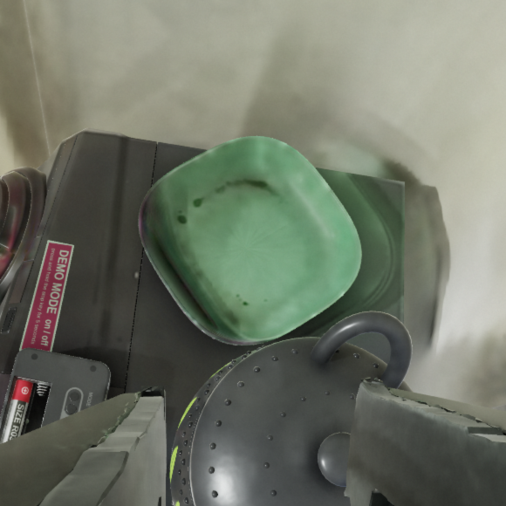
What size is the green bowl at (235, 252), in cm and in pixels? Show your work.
Physical size ≈ 13.4 cm
Edges: (195, 157), (305, 322)
Size in pixels = √((305 - 195)² + (322 - 157)²) = 198 px
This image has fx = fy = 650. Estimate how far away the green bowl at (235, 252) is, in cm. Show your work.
Distance = focal length · physical size / size in pixels = 650 · 13.4 / 198 = 44.0 cm
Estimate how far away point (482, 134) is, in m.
0.456
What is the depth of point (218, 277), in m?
0.440
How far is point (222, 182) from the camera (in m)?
0.455
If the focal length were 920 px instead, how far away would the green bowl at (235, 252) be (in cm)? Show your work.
Distance = focal length · physical size / size in pixels = 920 · 13.4 / 198 = 62.3 cm
